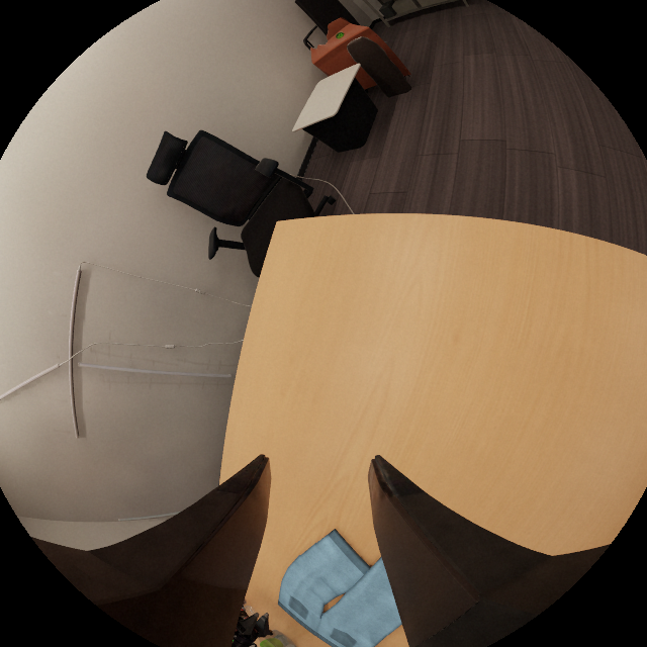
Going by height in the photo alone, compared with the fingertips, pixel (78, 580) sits lower.
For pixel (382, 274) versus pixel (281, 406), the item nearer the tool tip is pixel (382, 274).
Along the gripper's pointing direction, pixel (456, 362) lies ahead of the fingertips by 0.18 metres.
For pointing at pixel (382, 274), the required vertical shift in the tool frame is up.
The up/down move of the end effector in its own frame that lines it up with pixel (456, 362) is 0.02 metres down.
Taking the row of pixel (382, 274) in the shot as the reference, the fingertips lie below it.
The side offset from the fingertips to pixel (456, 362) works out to 0.15 metres to the right.
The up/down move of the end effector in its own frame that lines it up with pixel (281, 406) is 0.16 metres down.
